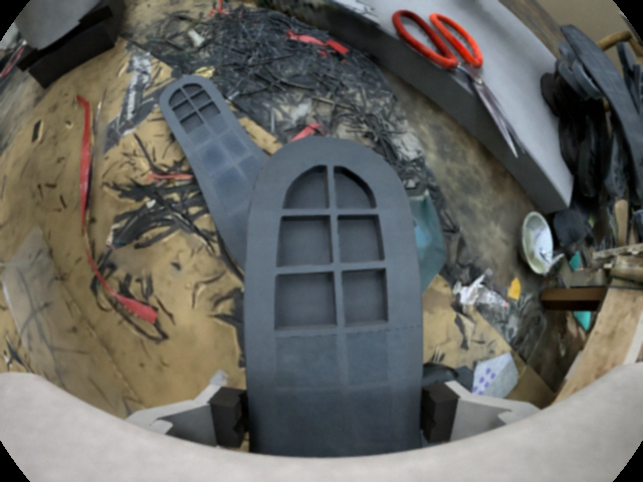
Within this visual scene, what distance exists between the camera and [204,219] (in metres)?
0.213

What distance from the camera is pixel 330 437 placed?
75 millimetres

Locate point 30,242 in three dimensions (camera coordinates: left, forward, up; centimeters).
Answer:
(33.3, 16.3, -0.2)

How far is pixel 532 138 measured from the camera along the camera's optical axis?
25.4 cm

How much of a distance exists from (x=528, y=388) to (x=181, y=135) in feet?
1.805

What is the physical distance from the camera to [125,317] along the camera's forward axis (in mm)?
186

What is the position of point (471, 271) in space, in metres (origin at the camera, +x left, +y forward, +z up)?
(-0.172, 0.263, -0.035)

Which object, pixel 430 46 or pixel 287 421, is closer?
pixel 287 421

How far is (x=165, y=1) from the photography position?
238 mm

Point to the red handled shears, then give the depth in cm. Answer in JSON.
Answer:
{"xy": [493, 105], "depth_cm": 22.7}

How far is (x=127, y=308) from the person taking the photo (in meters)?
0.184

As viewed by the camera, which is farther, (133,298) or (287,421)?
(133,298)

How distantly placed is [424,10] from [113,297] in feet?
1.715

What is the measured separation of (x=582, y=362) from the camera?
0.148 m

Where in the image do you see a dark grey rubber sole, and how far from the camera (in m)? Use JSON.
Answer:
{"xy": [315, 281], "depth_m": 0.088}

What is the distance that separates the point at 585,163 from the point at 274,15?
1.580 feet

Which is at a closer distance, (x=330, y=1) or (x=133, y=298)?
(x=133, y=298)

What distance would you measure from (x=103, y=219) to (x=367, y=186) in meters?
0.250

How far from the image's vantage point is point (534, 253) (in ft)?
0.938
